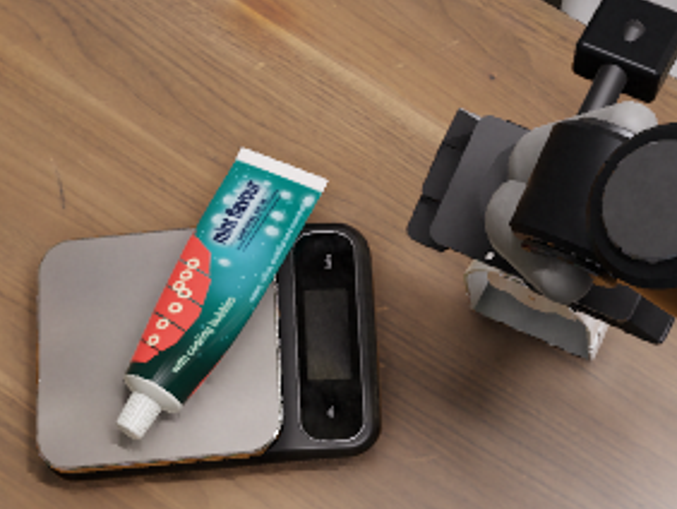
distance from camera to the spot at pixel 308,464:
102.2cm
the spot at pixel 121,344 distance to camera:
103.3cm
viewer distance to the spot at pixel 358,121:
110.5cm
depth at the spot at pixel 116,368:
102.8cm
